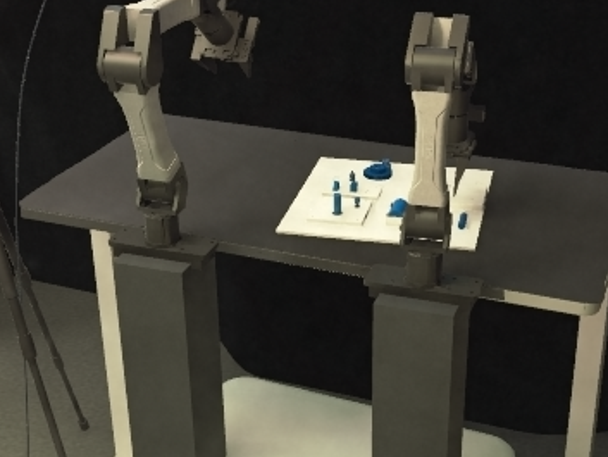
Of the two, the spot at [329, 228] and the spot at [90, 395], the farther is the spot at [90, 395].
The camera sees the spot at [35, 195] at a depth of 229 centimetres.
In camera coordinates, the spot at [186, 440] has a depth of 213 centimetres.
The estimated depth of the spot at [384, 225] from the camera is 211 centimetres.
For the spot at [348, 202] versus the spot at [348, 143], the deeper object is the spot at [348, 143].
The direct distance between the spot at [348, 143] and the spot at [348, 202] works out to 37 centimetres.
